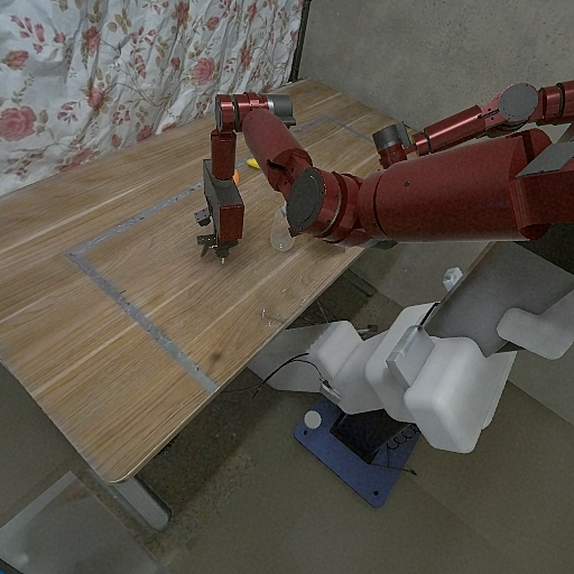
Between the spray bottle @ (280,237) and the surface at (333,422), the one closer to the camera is the spray bottle @ (280,237).
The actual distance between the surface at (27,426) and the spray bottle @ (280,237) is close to 125.1 centimeters.
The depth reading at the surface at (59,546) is 94.8 centimeters.
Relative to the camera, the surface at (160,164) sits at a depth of 106.8 centimeters.
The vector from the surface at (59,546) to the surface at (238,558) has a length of 56.0 centimeters.
